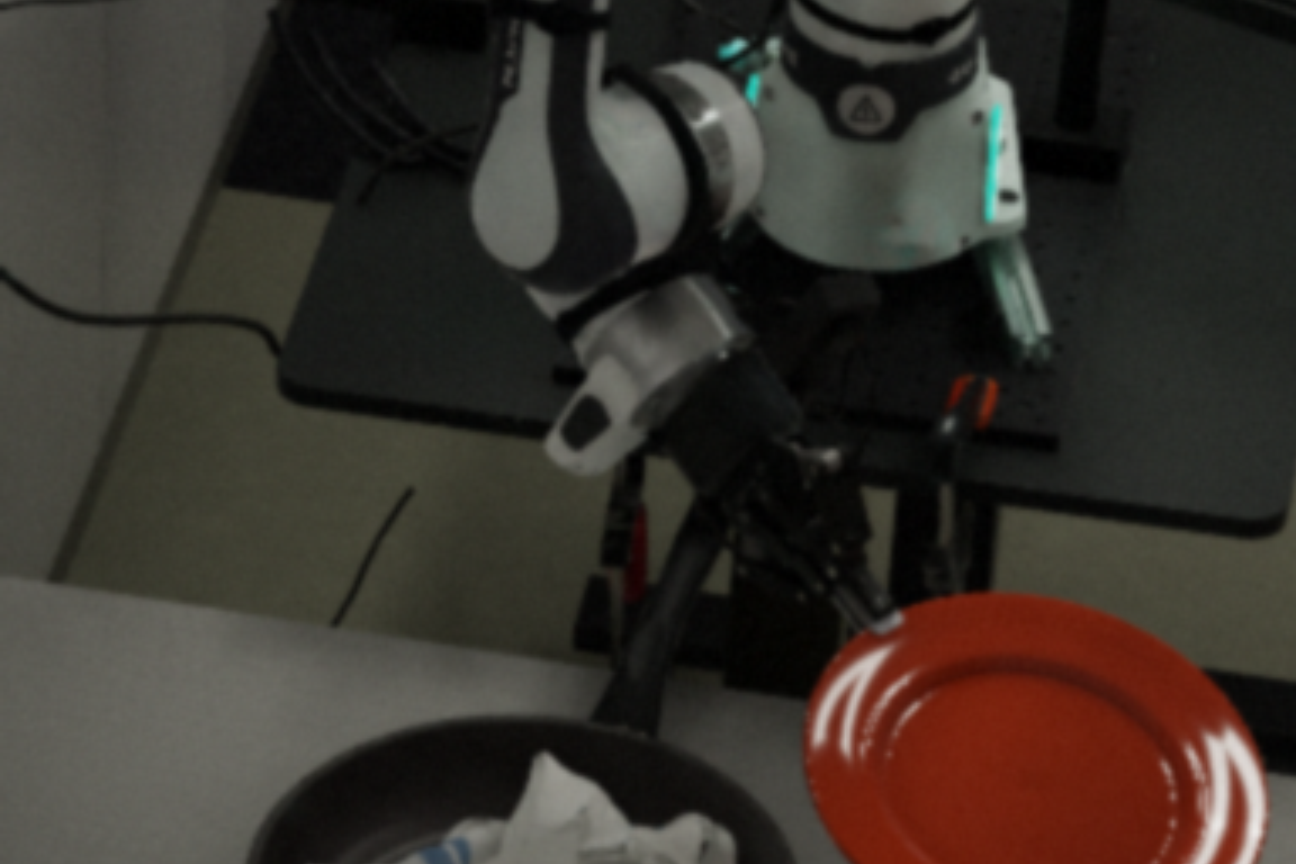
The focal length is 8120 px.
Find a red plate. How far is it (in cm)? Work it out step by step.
Location: (1098, 815)
Edges: (807, 777), (1265, 777)
Apparent span = 1265 - 807 = 458 px
Physical span ≈ 25.9 cm
Distance = focal length × physical span / apparent span = 8120 × 25.9 / 458 = 459.2 cm
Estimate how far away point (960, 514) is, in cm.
481.3
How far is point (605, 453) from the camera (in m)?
4.543
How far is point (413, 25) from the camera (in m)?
5.095
